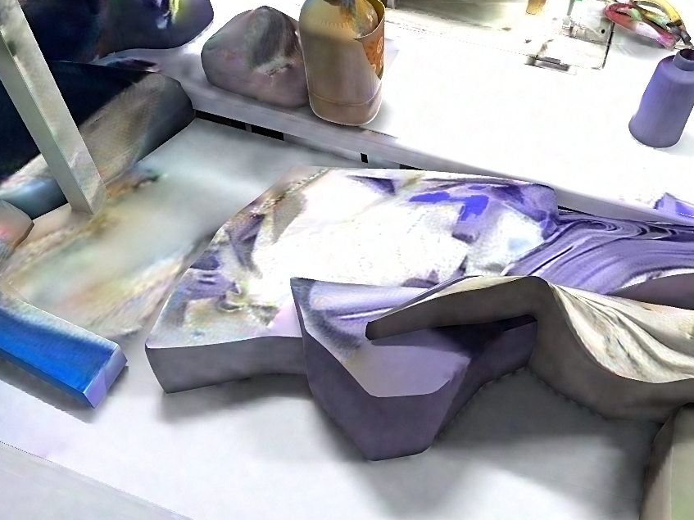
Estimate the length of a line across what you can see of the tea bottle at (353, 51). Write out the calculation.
Real span ≈ 9.6 cm
Endpoints: (302, 50), (384, 52)
Apparent span = √((384 − 302)² + (52 − 50)²) = 82 px
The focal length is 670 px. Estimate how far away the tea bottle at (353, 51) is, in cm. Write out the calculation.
Distance = focal length × real span / apparent span = 670 × 9.6 / 82 = 78.4 cm
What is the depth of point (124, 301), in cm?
72.5
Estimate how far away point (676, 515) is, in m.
0.513
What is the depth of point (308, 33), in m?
0.736
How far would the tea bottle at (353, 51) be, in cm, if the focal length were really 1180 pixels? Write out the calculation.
Distance = focal length × real span / apparent span = 1180 × 9.6 / 82 = 138.1 cm
